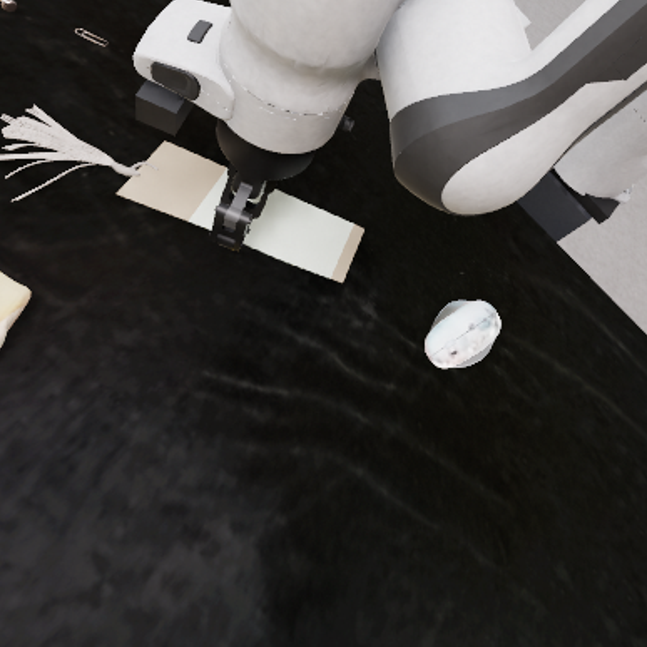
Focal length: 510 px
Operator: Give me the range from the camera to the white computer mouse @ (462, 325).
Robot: 52.2 cm
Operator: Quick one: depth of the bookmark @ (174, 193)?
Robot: 51.3 cm
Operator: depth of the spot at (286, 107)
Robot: 31.3 cm
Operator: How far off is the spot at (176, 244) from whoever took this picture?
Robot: 50.6 cm
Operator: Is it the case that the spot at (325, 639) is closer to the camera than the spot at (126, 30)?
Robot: yes
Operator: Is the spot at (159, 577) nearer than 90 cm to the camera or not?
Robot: yes
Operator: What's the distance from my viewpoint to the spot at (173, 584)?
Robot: 43.7 cm
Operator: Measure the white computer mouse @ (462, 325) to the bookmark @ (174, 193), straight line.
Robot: 30.7 cm
